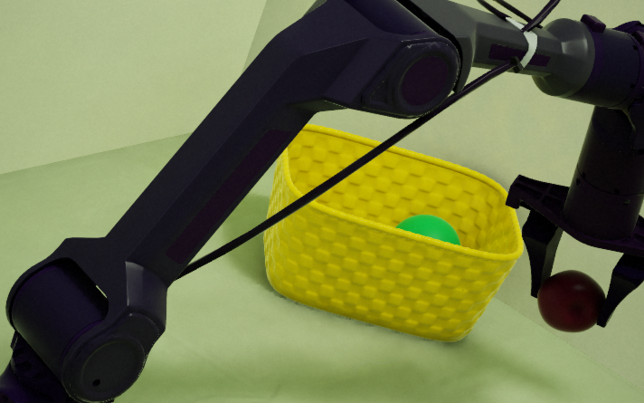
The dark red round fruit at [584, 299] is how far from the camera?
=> 2.07 m.
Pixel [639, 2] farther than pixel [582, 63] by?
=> 0.41 m.
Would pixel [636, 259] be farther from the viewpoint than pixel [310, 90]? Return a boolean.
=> True
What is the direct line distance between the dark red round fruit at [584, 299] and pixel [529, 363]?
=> 0.26 m.
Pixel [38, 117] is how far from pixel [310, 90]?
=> 0.61 m.
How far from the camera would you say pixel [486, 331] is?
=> 2.35 m.
